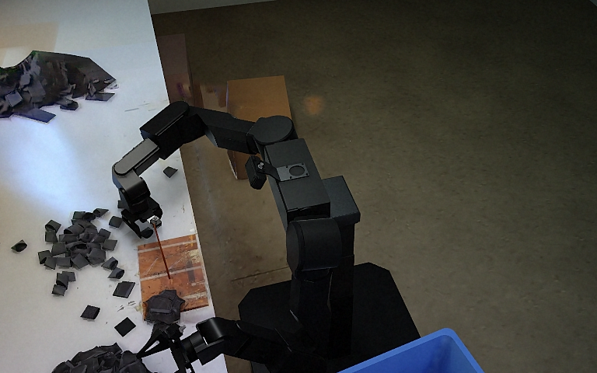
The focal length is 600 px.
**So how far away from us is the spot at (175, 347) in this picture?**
Roughly 1.39 m.

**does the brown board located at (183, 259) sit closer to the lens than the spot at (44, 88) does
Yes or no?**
Yes.

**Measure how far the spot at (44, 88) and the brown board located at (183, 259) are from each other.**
About 1.11 m.

